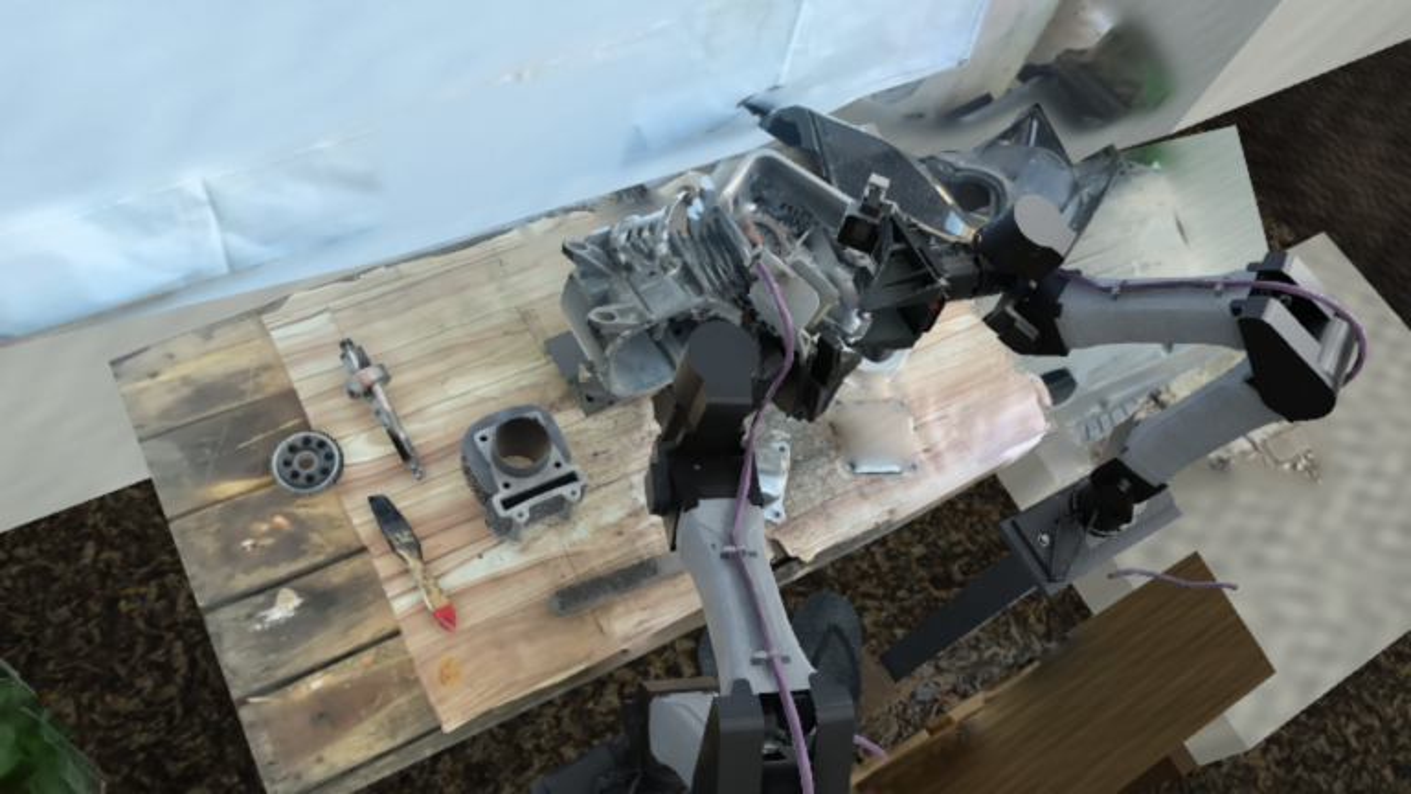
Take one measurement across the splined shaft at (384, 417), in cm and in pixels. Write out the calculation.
True size: about 17.1 cm
Opposite edges: (345, 338), (417, 481)
Size in the image = sqrt((417 - 345)^2 + (481 - 338)^2) = 160 px
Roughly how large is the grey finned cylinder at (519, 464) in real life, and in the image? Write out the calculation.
True size: about 12.6 cm
Opposite edges: (495, 411), (545, 521)
Size in the image = sqrt((545 - 495)^2 + (521 - 411)^2) = 121 px
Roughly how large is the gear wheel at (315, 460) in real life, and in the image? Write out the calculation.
True size: about 7.1 cm
Opposite edges: (272, 472), (343, 454)
Size in the image = sqrt((343 - 272)^2 + (472 - 454)^2) = 73 px
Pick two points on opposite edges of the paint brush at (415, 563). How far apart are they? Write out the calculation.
True size: about 16.3 cm
Opposite edges: (374, 494), (455, 629)
Size in the image = sqrt((455 - 374)^2 + (629 - 494)^2) = 157 px
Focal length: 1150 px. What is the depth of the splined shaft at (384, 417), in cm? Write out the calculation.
Distance = focal length * true size / size in the image = 1150 * 17.1 / 160 = 122.9 cm
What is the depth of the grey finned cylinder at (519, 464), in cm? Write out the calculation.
Distance = focal length * true size / size in the image = 1150 * 12.6 / 121 = 119.8 cm
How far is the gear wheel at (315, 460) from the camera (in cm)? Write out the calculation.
Distance = focal length * true size / size in the image = 1150 * 7.1 / 73 = 111.8 cm
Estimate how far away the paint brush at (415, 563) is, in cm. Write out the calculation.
Distance = focal length * true size / size in the image = 1150 * 16.3 / 157 = 119.4 cm
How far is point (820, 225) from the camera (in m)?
1.48
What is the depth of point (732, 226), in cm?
122.5
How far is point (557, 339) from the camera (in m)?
1.31
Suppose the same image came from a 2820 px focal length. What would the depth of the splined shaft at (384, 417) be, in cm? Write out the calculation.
Distance = focal length * true size / size in the image = 2820 * 17.1 / 160 = 301.4 cm
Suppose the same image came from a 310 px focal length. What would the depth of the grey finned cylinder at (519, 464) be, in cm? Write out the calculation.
Distance = focal length * true size / size in the image = 310 * 12.6 / 121 = 32.3 cm
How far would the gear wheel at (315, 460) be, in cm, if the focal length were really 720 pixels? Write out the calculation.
Distance = focal length * true size / size in the image = 720 * 7.1 / 73 = 70.0 cm
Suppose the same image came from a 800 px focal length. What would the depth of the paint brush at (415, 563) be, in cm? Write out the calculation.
Distance = focal length * true size / size in the image = 800 * 16.3 / 157 = 83.1 cm
